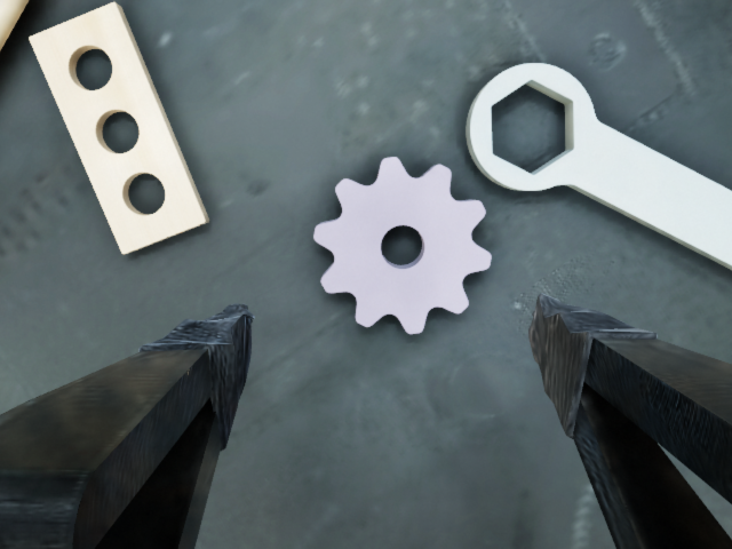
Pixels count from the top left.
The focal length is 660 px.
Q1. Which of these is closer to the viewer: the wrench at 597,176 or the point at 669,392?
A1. the point at 669,392

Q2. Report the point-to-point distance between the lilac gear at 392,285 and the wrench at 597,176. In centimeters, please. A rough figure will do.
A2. ~7 cm

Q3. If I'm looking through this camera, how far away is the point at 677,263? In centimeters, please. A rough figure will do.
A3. ~21 cm

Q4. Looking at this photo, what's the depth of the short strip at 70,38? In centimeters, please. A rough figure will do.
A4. ~20 cm

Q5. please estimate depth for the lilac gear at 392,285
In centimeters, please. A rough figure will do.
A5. ~20 cm

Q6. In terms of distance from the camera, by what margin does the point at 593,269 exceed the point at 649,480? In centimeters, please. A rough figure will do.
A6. ~10 cm

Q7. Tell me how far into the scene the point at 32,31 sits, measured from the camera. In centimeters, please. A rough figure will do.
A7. ~20 cm

